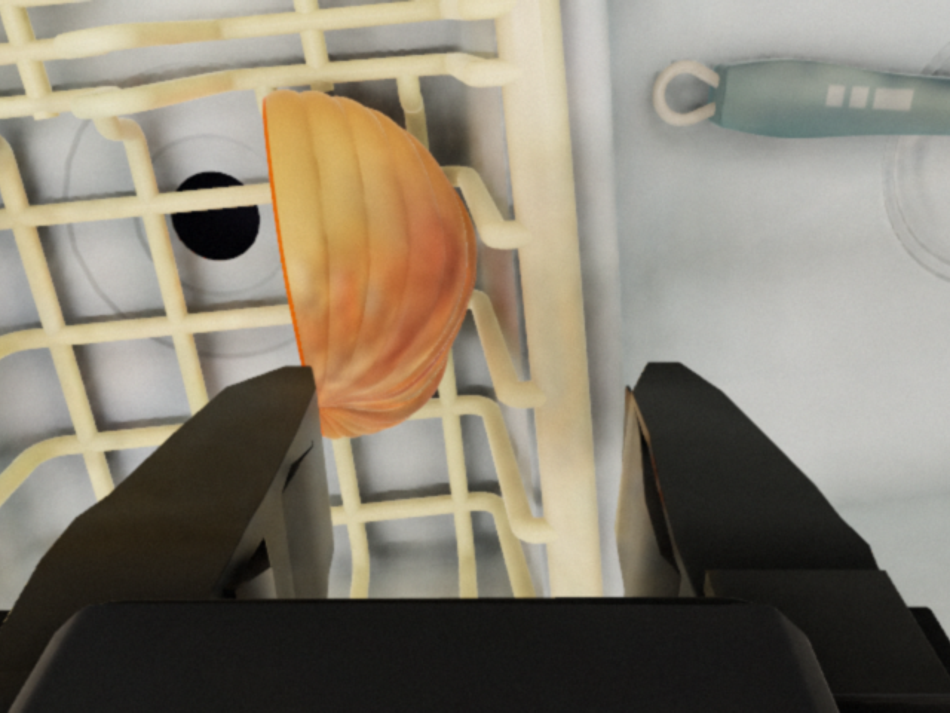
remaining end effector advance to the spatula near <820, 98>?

Around 9.0 cm

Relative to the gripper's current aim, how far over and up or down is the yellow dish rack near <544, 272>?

Right: 1.0 cm, then up: 1.1 cm

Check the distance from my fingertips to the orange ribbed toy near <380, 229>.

Around 3.9 cm

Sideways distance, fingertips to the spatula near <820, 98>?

Right: 6.8 cm

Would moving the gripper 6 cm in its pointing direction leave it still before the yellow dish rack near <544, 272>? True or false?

False

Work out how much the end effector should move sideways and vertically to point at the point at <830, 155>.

Right: 7.6 cm, then up: 0.9 cm

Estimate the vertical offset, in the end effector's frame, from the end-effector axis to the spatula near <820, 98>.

Up: 2.3 cm

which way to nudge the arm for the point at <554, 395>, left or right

Right

